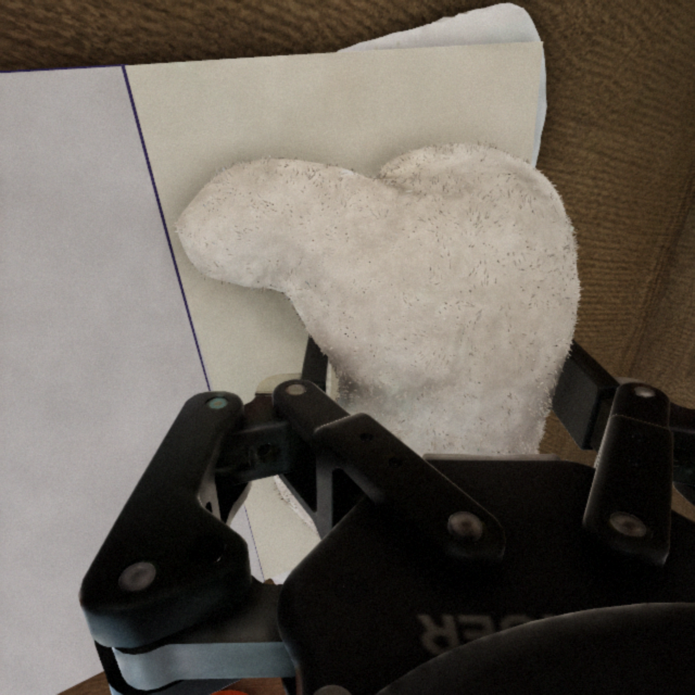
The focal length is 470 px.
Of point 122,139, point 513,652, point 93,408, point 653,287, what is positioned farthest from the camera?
point 653,287

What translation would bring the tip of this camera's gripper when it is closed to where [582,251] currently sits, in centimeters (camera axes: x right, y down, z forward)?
(9.8, -5.2, 8.5)

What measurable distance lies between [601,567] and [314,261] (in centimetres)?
9.1

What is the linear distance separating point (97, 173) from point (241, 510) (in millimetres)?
149

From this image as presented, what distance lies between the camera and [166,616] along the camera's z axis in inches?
2.68

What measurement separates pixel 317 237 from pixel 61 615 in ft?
0.600

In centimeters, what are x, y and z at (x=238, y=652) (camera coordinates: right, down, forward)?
(-1.6, 4.6, 7.1)

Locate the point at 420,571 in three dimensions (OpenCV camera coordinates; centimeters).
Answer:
(1.1, 3.5, 7.4)

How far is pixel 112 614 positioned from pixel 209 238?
94 millimetres

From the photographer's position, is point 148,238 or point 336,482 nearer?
point 336,482

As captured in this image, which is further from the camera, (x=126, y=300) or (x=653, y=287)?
(x=653, y=287)

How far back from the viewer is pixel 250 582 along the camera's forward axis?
0.251 ft

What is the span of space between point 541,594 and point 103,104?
6.27 inches

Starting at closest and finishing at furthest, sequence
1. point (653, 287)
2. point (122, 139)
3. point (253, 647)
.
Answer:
1. point (253, 647)
2. point (122, 139)
3. point (653, 287)

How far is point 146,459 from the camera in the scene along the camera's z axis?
0.596 feet

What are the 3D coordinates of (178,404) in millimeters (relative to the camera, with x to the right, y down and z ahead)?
(-65, 22, 180)

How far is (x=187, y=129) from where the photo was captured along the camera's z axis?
0.482ft

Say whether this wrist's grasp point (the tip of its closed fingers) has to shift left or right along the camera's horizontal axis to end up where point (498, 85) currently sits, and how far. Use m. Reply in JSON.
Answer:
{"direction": "right", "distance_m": 0.028}

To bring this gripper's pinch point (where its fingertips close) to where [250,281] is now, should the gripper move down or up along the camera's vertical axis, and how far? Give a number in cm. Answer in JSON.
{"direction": "up", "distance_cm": 1.9}

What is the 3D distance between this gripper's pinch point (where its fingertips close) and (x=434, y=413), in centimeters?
4.5

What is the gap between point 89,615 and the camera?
0.066 metres

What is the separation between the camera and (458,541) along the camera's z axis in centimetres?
7.1

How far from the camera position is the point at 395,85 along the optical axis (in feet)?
0.548

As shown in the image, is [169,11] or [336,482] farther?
[169,11]

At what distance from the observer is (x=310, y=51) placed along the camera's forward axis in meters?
0.169

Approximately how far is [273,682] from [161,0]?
14.28 inches

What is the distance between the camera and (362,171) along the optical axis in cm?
17.5
